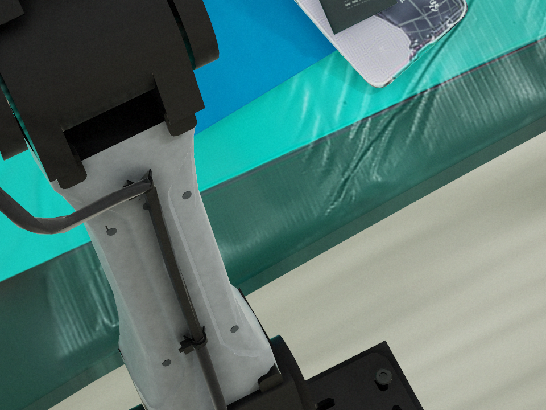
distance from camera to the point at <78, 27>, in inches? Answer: 26.4
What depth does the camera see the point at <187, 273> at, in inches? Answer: 30.8
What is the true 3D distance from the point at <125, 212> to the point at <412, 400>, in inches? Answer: 12.9
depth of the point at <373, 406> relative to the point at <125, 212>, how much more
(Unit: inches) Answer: 10.5
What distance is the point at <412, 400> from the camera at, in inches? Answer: 40.1
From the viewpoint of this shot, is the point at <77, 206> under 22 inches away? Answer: No
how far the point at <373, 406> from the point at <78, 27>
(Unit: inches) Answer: 15.7
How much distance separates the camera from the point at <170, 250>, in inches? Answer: 29.9
